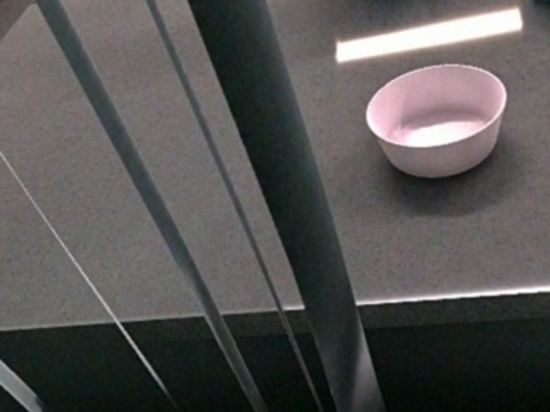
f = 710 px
the spot at pixel (101,46) vs the pink bowl at (448,121) nearer: pink bowl at (448,121)
closest between the spot at pixel (164,161) and the spot at pixel (268,91): spot at pixel (268,91)
the spot at pixel (133,189) distance from viewpoint (centimetres): 75.0
true distance the spot at pixel (268,91) to the pink bowl at (448,121) (centimetres): 36.4
the spot at pixel (521,184) depth from viewpoint (centimetres): 59.6
distance camera to the spot at pixel (531,180) (centimetres): 59.7
camera depth of the spot at pixel (167,360) (centimetres): 67.3
